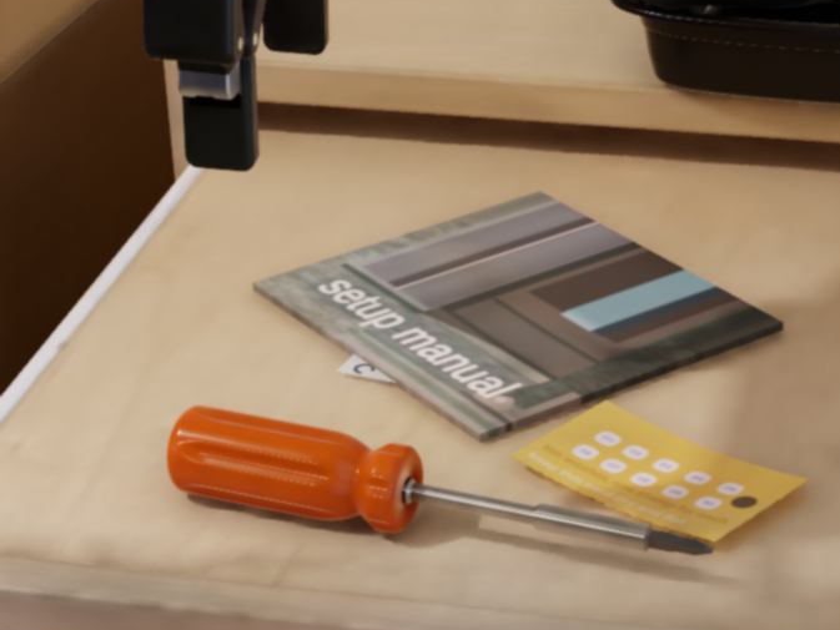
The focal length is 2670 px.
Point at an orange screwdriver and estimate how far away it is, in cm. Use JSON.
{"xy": [196, 465], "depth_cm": 89.5}
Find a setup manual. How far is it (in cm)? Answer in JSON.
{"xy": [421, 311], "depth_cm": 102.3}
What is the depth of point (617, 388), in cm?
96.9
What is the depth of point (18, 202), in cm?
128.3
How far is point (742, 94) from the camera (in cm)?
111.3
